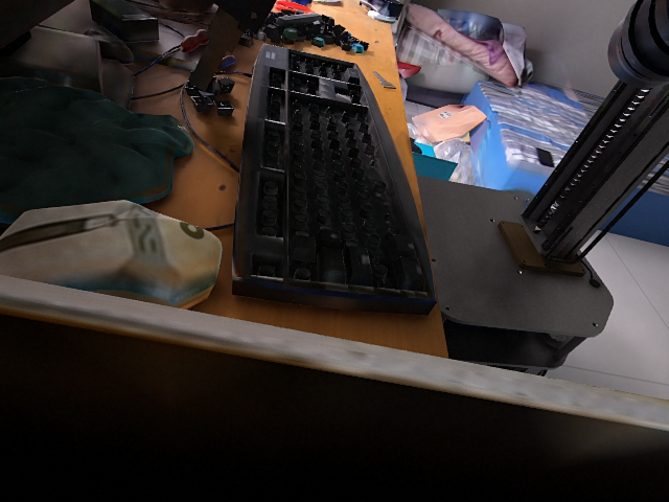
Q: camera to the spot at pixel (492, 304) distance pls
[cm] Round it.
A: 86
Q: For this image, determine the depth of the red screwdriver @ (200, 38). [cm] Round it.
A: 50
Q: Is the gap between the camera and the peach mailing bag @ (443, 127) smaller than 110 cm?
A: No
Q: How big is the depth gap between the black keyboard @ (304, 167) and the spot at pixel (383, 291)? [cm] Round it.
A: 9
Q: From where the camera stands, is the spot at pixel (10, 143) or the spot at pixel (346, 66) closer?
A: spot at pixel (10, 143)
